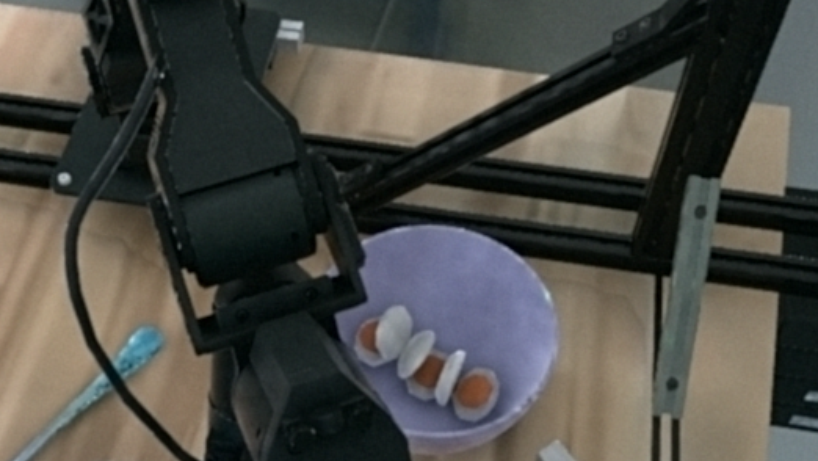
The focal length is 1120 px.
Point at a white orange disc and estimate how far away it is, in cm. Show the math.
Pixel: (481, 388)
Edges: (442, 372), (493, 406)
Span in pixels = sqrt((493 - 442)**2 + (406 - 372)**2) = 61 px
Real span ~ 3.9 cm
Distance = focal length * real span / span in pixels = 1120 * 3.9 / 61 = 71.6 cm
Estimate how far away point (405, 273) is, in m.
0.743
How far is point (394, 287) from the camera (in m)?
0.746
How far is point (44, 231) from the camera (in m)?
0.814
